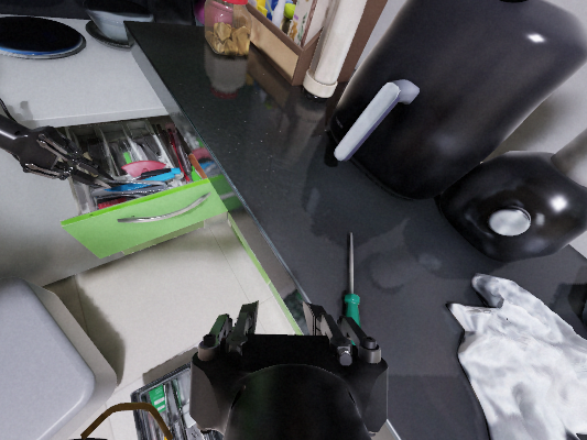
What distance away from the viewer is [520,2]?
27.1 centimetres

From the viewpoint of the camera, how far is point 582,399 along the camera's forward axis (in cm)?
30.3

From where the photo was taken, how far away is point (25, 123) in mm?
407

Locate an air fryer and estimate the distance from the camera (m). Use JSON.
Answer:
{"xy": [450, 95], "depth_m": 0.316}

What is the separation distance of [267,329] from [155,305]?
500 millimetres

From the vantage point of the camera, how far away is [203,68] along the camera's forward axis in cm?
48.6

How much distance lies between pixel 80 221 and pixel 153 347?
69.6 centimetres

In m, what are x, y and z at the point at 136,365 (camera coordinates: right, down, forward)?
(-0.601, 0.551, 0.794)

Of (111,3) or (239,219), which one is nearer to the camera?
(239,219)

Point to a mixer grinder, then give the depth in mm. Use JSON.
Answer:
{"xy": [560, 187], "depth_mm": 346}

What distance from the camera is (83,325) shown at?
2.626 feet

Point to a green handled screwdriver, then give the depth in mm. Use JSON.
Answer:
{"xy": [350, 299], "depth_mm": 276}

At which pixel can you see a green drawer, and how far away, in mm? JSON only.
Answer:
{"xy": [128, 232], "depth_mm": 488}

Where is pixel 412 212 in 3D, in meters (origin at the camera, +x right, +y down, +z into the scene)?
(0.213, -0.013, 0.432)

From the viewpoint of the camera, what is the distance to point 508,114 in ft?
1.014

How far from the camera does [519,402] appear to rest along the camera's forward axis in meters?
0.274

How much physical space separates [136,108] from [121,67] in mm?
185

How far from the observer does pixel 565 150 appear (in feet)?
1.159

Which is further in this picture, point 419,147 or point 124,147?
point 124,147

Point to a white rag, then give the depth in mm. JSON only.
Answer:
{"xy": [507, 360], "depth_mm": 302}

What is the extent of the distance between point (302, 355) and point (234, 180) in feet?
0.919
